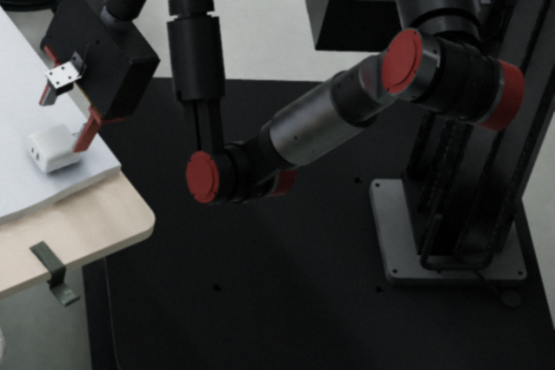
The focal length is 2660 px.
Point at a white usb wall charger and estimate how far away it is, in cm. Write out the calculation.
Location: (51, 141)
Edge pixels: (48, 128), (62, 167)
Size in the image = sqrt((62 - 48)**2 + (167 - 128)**2) = 41 px
True size ~ 5.0 cm
Distance from the camera = focal length * true size / size in the image = 2660 * 5.0 / 41 = 324.4 cm
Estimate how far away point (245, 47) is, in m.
4.235
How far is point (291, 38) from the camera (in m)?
4.262
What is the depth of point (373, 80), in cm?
279.2
